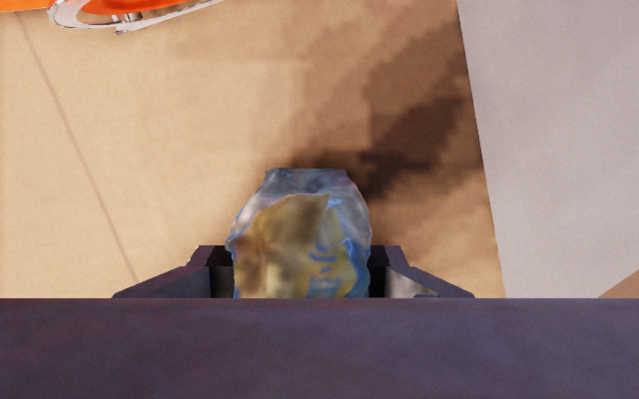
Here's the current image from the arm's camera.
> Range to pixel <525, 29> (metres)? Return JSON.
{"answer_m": 0.253}
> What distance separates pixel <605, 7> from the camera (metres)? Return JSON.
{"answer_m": 0.250}
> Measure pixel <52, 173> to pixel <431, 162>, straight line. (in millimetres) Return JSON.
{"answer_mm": 122}
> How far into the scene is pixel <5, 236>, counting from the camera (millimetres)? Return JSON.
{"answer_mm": 155}
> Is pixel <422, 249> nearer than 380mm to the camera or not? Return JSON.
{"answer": true}
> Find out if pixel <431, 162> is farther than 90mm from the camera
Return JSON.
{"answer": true}
